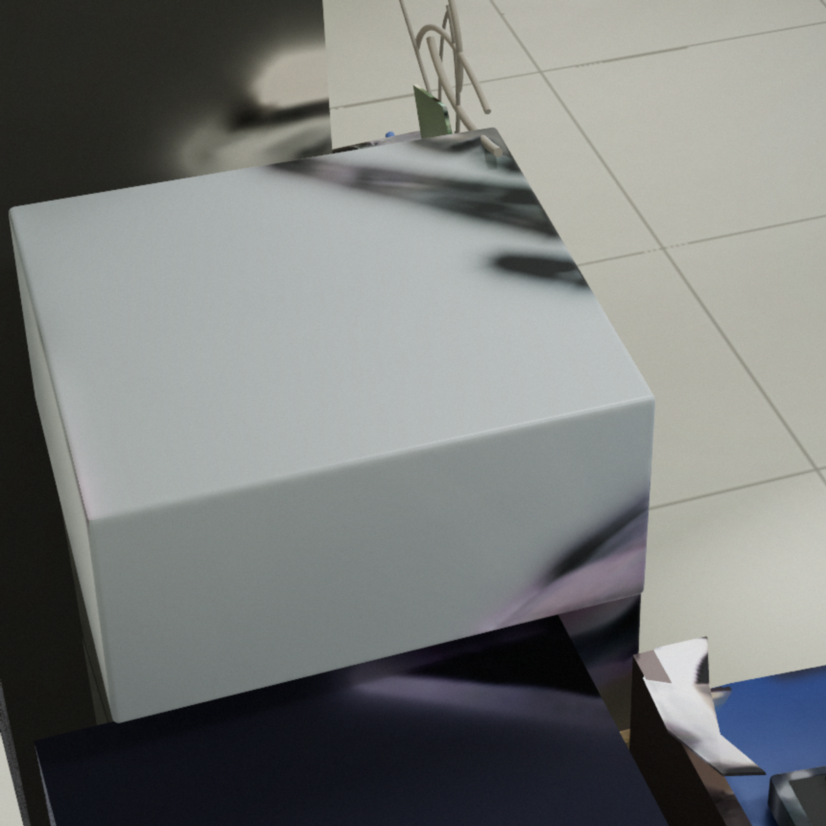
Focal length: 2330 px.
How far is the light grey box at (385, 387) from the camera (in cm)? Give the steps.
Real size: about 42.7 cm
Edges: (52, 468), (616, 332)
Size in pixels = sqrt((616 - 52)^2 + (468 - 332)^2) = 580 px
Distance = focal length * real size / size in pixels = 2330 * 42.7 / 580 = 171.5 cm
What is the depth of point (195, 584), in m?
1.624
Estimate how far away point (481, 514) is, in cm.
169.6
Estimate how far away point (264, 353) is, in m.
1.716
